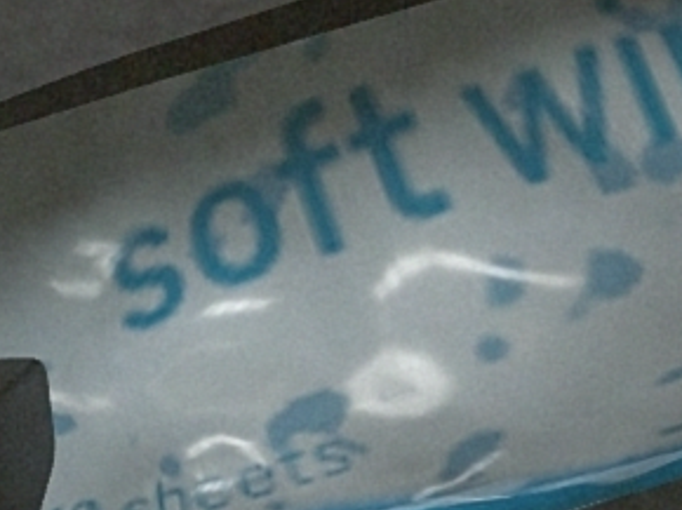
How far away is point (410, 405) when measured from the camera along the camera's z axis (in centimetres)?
16.3

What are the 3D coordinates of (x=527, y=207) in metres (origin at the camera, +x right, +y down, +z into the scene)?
(0.025, -0.006, 0.162)

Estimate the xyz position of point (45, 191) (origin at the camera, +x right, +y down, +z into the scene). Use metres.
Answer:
(-0.045, -0.010, 0.183)

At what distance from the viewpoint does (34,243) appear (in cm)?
17.9

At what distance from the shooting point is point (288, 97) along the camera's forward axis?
177mm

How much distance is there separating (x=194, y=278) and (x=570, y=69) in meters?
0.061

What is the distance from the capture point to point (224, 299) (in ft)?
0.530

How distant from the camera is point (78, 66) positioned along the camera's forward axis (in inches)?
4.14

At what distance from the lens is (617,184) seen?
0.163 m

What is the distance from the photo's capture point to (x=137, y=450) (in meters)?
0.169

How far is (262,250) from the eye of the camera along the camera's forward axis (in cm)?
16.4

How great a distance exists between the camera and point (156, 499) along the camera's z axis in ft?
0.553

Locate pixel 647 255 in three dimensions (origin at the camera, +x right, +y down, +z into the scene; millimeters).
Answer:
(40, 0, 158)
